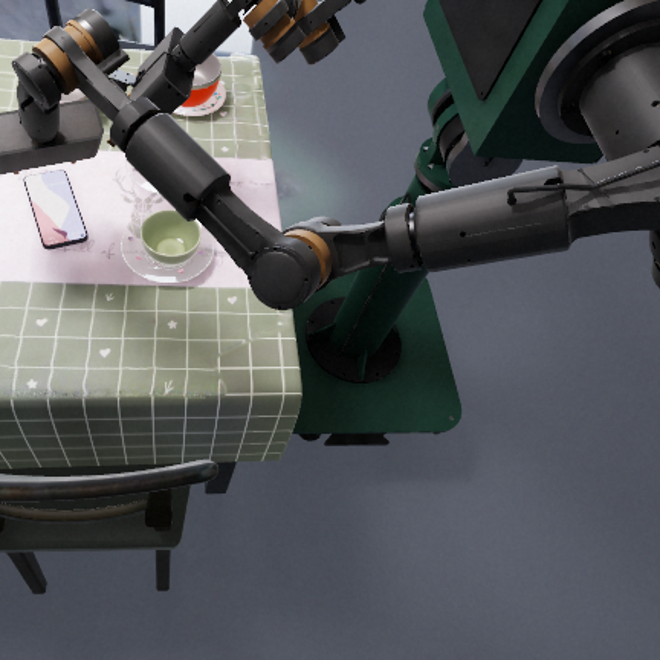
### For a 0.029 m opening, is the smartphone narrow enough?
No.

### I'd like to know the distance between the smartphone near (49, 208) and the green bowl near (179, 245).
0.218 m.

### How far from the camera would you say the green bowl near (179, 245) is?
0.888 m.

